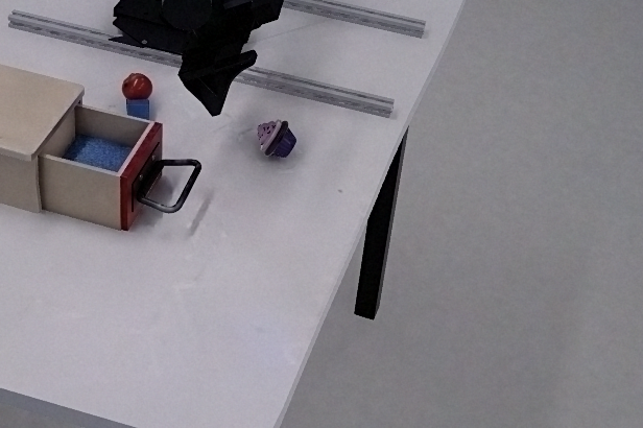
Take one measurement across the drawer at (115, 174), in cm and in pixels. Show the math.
True size ≈ 14.3 cm
Endpoints: (102, 225), (132, 115)
Size in pixels = √((132 − 102)² + (225 − 115)²) = 114 px
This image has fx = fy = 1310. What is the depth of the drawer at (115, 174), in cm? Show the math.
Distance from the camera = focal length × true size ÷ size in pixels = 1310 × 14.3 ÷ 114 = 164.3 cm
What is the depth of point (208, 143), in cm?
175.5
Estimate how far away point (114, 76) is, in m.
1.860
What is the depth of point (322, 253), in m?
1.603
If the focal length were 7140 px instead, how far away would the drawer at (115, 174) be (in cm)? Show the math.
Distance from the camera = focal length × true size ÷ size in pixels = 7140 × 14.3 ÷ 114 = 895.6 cm
